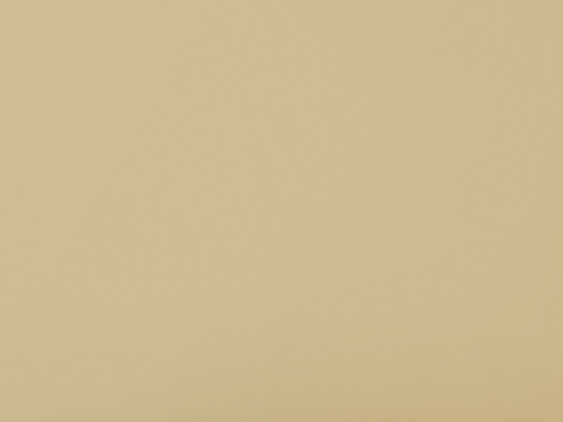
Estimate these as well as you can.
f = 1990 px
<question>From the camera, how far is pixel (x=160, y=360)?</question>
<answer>about 0.083 m</answer>
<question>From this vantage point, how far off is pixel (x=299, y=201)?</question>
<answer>about 0.080 m</answer>
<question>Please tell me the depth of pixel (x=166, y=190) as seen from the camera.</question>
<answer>about 0.080 m</answer>
